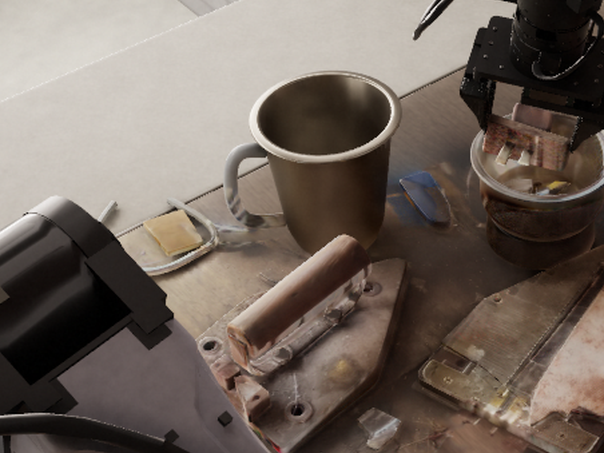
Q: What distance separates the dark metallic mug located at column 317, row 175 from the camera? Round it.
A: Estimated at 1.08 m.
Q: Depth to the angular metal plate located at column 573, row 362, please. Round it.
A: About 1.03 m.
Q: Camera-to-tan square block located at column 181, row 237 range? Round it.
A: The camera is 1.21 m from the tan square block located at column 181, row 237.
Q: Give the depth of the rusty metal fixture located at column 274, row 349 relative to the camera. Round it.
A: Looks like 1.07 m.
